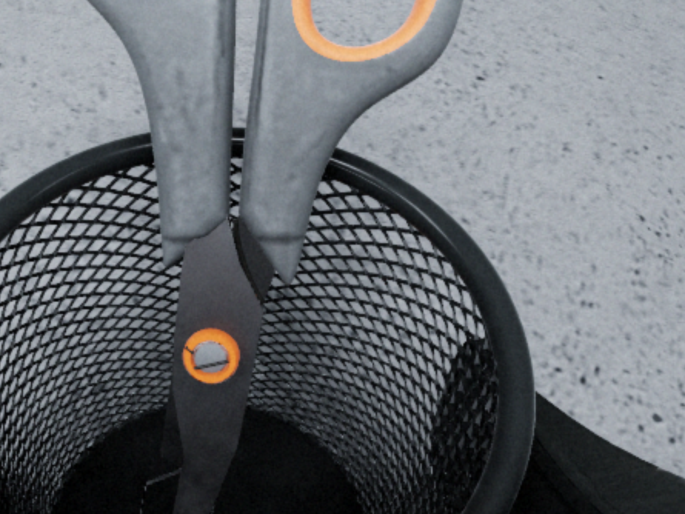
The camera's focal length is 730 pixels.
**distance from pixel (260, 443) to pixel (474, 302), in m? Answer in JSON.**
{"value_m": 0.096}

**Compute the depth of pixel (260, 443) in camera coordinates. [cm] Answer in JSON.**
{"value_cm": 18.9}

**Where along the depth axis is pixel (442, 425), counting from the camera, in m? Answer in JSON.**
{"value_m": 0.132}

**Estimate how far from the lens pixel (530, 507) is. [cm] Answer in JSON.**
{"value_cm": 9.6}

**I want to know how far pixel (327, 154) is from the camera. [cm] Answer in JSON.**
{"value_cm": 11.7}

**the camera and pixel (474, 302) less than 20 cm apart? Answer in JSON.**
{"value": true}

